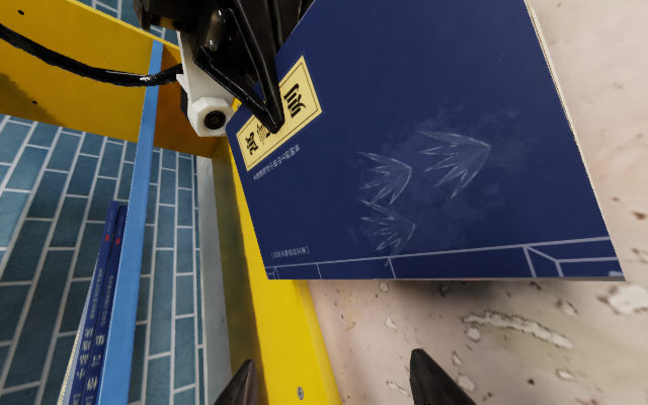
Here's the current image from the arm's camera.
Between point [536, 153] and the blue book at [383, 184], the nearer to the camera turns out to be point [536, 153].
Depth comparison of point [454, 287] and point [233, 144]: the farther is point [233, 144].
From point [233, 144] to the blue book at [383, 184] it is 14.0 cm.
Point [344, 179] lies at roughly 11.9 cm from the camera.
